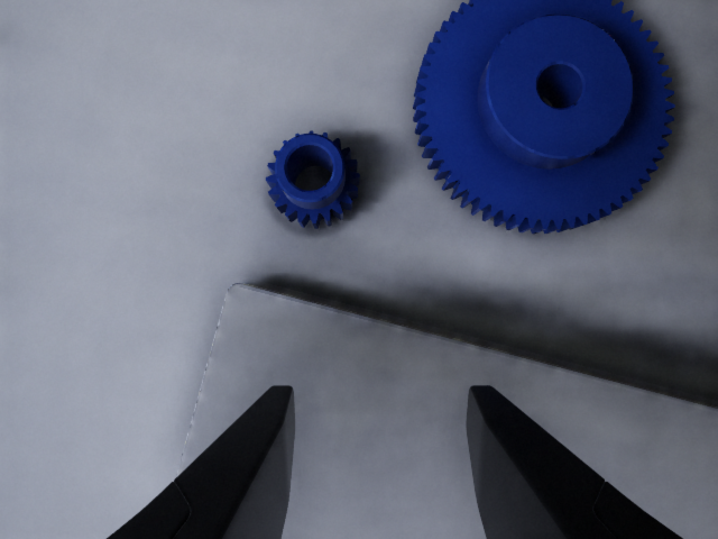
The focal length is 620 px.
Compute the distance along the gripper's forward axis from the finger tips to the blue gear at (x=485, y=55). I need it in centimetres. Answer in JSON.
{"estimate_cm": 5.9}
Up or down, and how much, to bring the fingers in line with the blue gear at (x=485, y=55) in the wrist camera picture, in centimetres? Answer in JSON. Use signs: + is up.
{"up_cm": 6.0}
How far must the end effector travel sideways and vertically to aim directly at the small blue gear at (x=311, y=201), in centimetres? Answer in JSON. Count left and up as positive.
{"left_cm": 1.5, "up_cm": 3.2}
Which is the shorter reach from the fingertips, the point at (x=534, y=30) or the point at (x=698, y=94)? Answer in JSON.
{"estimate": "point at (x=534, y=30)"}
